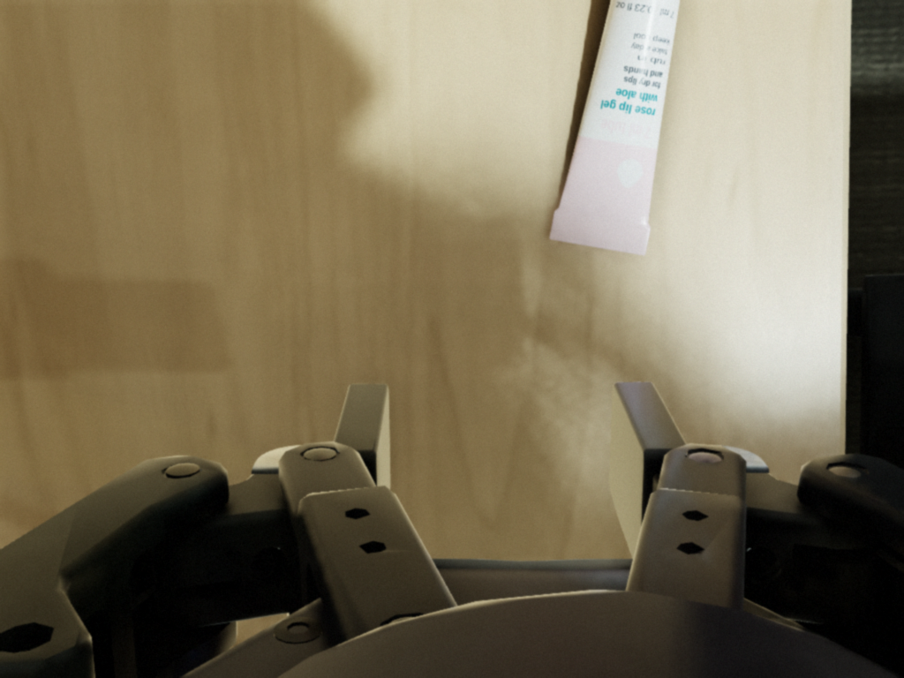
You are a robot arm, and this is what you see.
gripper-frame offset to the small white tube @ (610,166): 29 mm right / 42 mm up / 67 mm forward
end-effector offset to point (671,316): 45 mm right / 5 mm up / 70 mm forward
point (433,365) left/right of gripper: left
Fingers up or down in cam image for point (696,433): down
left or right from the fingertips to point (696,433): right
